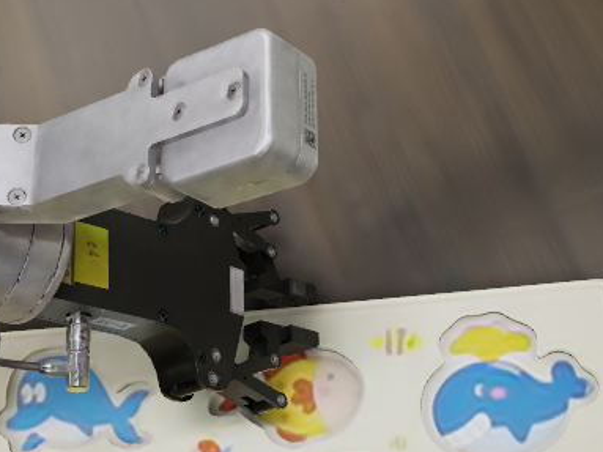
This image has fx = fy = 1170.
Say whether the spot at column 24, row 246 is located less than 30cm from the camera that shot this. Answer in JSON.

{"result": false}

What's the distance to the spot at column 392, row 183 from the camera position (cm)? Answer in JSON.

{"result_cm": 57}

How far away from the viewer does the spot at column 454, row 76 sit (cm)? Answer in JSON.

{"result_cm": 58}

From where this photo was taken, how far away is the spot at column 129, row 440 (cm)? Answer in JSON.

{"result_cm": 54}

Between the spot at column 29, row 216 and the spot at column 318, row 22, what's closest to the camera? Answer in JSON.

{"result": "spot at column 29, row 216"}

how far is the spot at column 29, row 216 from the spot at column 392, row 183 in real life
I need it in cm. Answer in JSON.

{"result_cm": 24}

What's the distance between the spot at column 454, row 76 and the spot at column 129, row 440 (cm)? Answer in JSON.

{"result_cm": 24}

